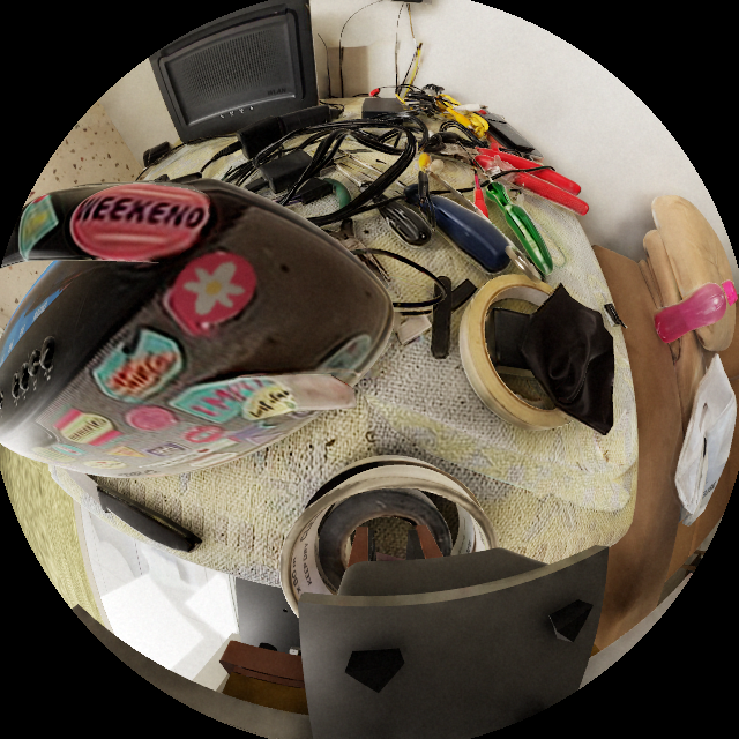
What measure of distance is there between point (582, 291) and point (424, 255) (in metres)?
0.149

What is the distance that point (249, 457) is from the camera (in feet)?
0.463

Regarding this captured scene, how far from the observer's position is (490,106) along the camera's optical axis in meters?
0.276

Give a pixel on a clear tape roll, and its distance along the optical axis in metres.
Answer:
(299, 564), 0.089 metres

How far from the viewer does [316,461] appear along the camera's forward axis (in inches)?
5.57

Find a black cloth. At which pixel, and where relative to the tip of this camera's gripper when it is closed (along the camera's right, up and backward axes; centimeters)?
[562, 367], offset (9.7, 7.3, -3.2)

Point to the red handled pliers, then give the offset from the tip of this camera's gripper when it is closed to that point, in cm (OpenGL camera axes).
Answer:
(554, 187), offset (18.2, 25.9, -9.1)

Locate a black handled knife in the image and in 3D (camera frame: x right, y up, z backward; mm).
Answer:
[142, 520], at (-161, -107, -116)

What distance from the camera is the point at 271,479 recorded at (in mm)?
138

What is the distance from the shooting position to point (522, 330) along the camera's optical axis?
14.6cm

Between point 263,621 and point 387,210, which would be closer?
point 387,210

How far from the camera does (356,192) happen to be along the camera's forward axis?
0.197 meters

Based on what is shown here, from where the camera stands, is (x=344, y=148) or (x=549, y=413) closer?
(x=549, y=413)

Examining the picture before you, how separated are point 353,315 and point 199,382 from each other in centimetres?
5.4

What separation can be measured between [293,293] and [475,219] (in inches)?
6.17

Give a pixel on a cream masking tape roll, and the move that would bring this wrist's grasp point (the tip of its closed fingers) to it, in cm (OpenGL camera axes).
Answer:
[487,293], offset (6.7, 12.0, -6.5)

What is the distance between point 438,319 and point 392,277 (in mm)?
43

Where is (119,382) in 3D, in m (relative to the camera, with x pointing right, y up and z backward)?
(-0.064, -0.003, -0.046)

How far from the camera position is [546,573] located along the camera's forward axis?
13 millimetres

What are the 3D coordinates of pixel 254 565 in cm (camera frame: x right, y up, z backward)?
(-7.2, -12.3, -12.3)

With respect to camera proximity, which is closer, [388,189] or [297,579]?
[297,579]

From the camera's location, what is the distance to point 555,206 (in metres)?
0.204
